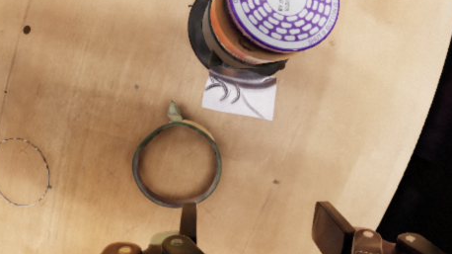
Question: Quick one: lateral offset from the jaws to the ring near x=174, y=117?
Answer: Left by 5cm.

Question: Which is nearer the gripper, the point at x=375, y=112 or the point at x=55, y=240?
Answer: The point at x=375, y=112.

Question: how far do the fingers have to go forward to get to the ring near x=174, y=117
Answer: 15cm.

